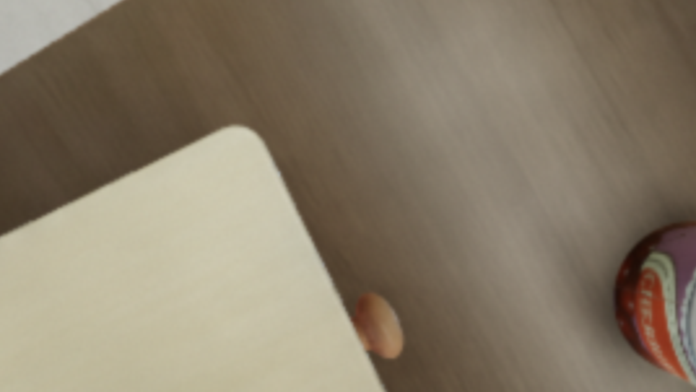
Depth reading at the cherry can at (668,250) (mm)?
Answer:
roughly 256 mm
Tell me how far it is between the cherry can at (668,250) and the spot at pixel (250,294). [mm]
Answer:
roughly 172 mm
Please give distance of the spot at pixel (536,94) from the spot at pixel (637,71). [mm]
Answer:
roughly 43 mm
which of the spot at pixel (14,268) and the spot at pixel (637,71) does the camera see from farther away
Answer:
the spot at pixel (637,71)
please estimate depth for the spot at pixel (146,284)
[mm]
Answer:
roughly 160 mm
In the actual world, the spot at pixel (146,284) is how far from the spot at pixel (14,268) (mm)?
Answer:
roughly 33 mm
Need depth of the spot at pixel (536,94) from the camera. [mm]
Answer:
roughly 281 mm
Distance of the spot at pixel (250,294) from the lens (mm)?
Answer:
roughly 162 mm
